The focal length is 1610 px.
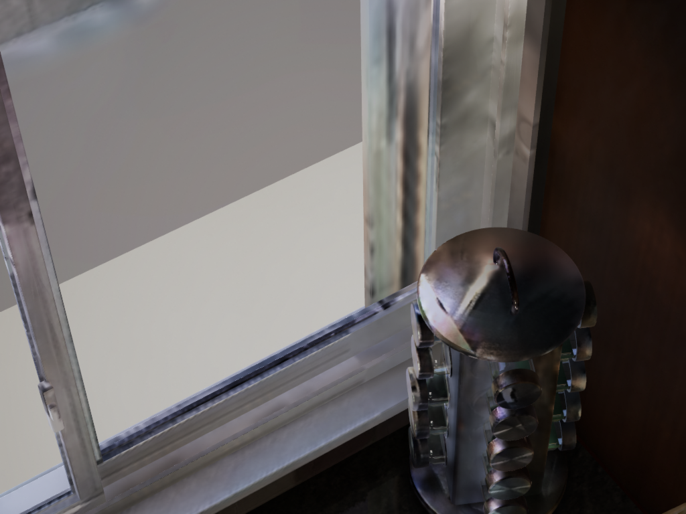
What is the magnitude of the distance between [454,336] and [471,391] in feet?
0.299

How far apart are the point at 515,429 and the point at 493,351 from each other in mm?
106

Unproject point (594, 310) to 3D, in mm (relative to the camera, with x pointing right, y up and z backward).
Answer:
(248, -52, -1585)

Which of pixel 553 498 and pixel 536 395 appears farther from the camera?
pixel 553 498

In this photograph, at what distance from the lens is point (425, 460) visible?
1.750 m

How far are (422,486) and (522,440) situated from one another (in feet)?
0.694

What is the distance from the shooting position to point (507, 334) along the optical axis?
1.531 meters

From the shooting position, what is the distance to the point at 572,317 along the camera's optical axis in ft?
5.070

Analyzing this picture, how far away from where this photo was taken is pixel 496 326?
60.47 inches

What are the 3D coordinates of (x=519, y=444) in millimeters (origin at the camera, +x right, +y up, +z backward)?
(177, -188, -1610)

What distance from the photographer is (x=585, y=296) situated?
1.585 meters

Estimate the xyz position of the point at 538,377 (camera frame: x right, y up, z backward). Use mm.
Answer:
(187, -116, -1538)

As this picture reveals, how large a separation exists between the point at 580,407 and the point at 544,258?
0.210 metres

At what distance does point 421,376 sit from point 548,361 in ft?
0.431

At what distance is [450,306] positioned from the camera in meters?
1.553

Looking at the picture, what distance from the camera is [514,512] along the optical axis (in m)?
1.709

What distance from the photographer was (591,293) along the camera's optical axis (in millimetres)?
1587

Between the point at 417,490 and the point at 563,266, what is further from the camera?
the point at 417,490

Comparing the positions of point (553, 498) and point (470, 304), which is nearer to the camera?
point (470, 304)

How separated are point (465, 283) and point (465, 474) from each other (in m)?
0.257

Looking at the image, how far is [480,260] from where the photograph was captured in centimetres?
158.7
